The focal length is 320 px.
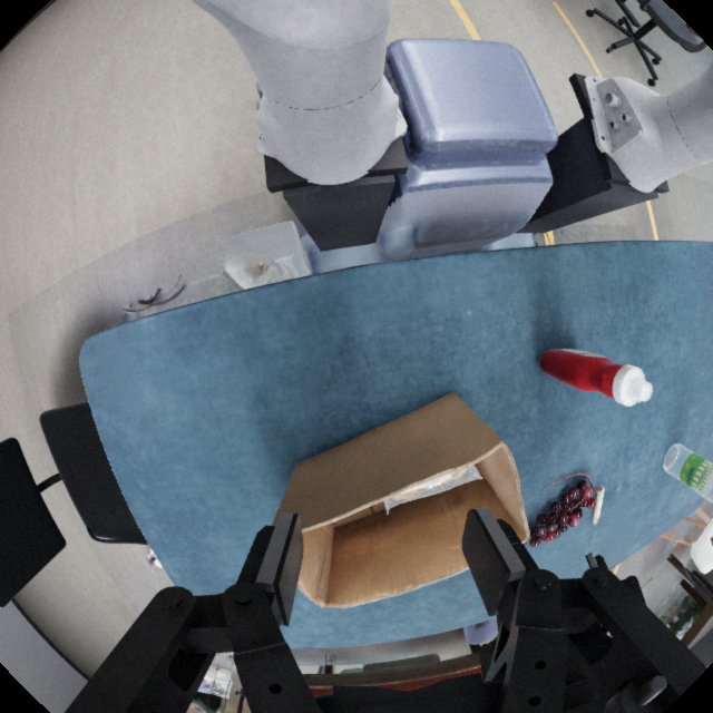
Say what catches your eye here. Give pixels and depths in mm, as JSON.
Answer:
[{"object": "clear water bottle", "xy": [673, 461], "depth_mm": 396}, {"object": "grapes", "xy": [554, 531], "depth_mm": 399}, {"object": "red bottle", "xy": [565, 365], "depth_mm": 328}]

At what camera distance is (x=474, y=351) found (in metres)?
0.391

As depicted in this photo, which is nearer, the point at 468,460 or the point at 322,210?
the point at 468,460

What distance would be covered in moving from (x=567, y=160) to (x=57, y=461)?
1.653 meters

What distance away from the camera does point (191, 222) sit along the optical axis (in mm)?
1070

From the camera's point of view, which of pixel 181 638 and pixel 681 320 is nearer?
pixel 181 638

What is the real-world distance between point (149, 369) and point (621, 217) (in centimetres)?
178.7

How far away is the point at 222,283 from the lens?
1.111m

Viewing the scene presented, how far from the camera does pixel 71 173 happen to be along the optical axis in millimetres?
1001

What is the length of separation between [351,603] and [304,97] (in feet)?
1.560

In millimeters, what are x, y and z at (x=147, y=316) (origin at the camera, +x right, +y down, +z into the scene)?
(-290, -55, 383)

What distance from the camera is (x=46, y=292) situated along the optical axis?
3.609ft

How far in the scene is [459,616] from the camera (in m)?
0.478

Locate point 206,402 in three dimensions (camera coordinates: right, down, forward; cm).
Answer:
(-20.2, 6.2, 40.2)

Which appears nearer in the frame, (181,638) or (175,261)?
(181,638)

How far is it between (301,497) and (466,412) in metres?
0.196

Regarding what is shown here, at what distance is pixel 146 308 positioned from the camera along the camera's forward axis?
3.683 feet

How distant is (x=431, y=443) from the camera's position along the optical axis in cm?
30.3
